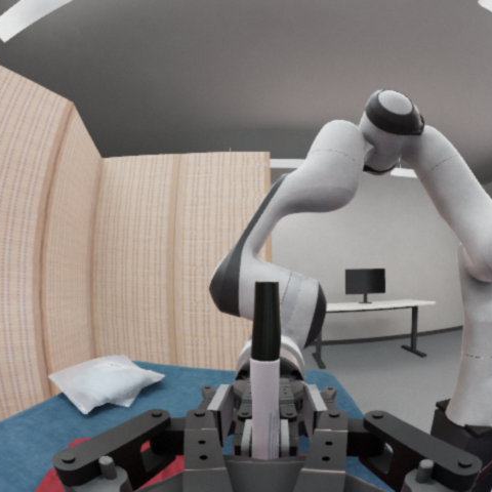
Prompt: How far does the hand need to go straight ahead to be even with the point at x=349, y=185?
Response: 0.258 m.

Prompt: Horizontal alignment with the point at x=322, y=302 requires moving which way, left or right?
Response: Right.

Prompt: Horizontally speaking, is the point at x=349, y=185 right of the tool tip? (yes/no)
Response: Yes.

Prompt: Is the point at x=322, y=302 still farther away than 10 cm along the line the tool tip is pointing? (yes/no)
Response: Yes.

